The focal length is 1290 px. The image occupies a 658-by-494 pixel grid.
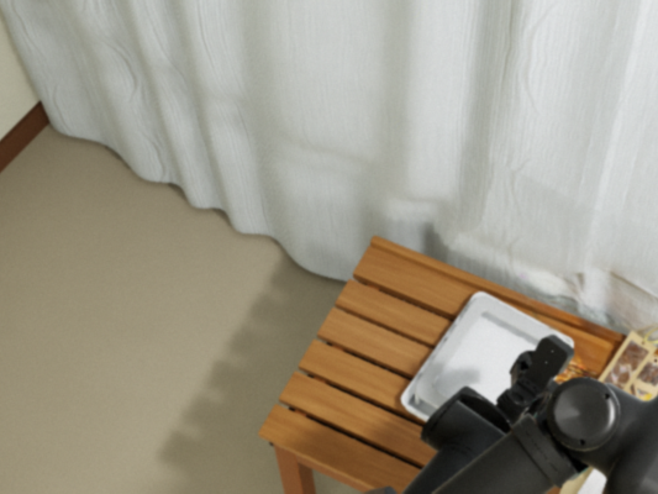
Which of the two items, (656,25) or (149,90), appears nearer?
(656,25)

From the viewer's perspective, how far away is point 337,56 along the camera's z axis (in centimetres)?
221.0

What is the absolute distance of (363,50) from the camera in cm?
217.2

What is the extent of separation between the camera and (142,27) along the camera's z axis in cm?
250.3

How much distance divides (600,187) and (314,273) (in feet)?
3.705

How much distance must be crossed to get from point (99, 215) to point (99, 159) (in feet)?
0.558

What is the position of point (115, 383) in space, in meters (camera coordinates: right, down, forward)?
(-0.479, 0.306, 2.901)

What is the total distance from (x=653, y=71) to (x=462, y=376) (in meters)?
0.787

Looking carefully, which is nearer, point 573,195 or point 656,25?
point 656,25

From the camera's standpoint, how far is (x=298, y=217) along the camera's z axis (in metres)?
2.826

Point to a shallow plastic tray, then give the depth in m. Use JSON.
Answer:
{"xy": [467, 322], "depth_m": 2.361}

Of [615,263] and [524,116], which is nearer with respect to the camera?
[524,116]

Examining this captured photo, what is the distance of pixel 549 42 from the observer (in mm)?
1852

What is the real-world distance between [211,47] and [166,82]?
310 mm

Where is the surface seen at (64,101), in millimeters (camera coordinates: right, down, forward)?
(-642, -353, 3148)

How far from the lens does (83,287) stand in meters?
3.045

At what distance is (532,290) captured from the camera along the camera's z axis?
2.454m

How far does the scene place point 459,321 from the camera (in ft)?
7.755
